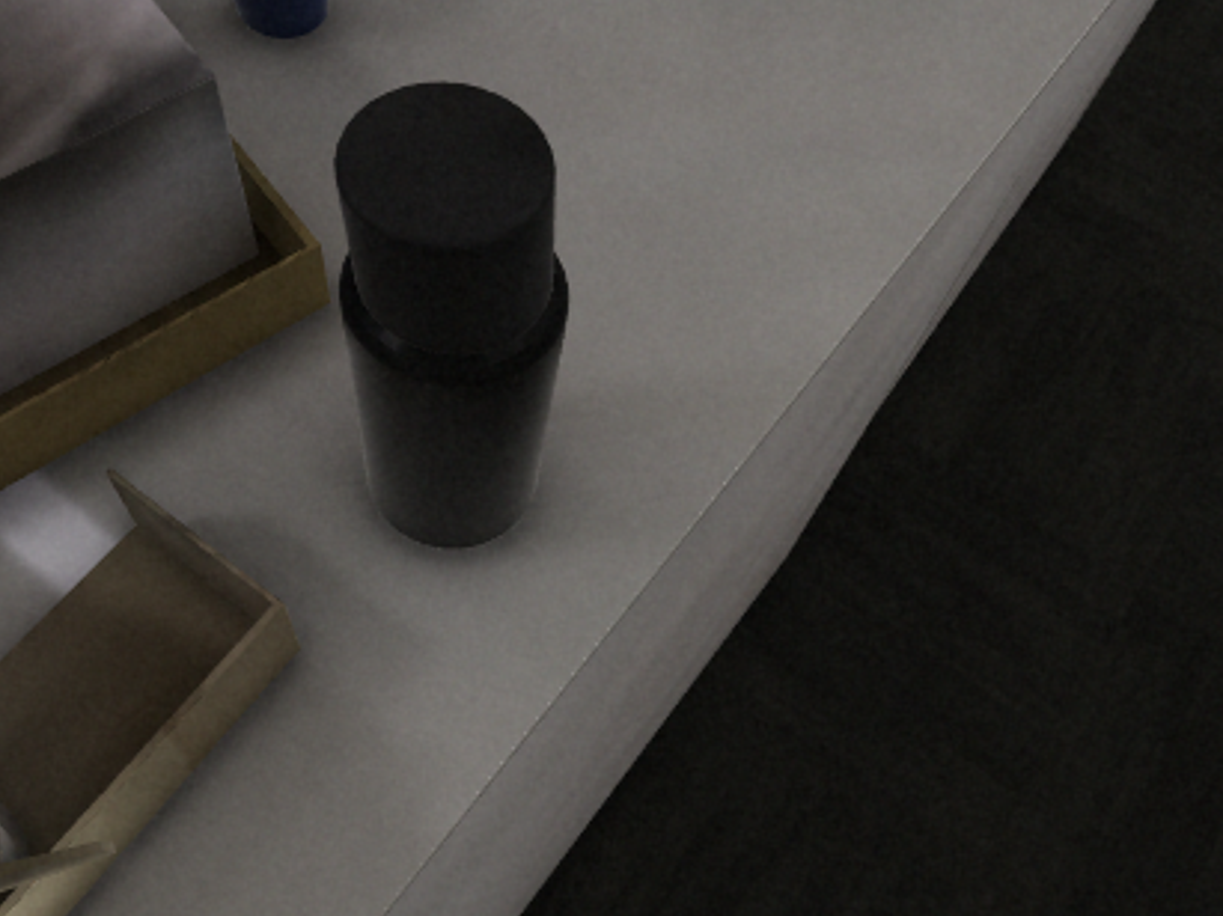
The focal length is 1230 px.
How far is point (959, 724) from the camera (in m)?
1.587
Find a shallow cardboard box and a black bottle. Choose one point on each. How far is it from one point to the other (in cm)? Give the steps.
Shallow cardboard box: at (248, 295), depth: about 55.3 cm
Black bottle: at (432, 168), depth: about 36.3 cm
Offset in the image plane: about 10.1 cm
Depth offset = 55.3 - 36.3 = 19.0 cm
Total distance = sqrt(offset in the image plane^2 + depth offset^2) = sqrt(10.1^2 + 19.0^2) = 21.5 cm
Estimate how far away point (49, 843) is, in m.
0.471
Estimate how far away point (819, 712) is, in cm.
158.5
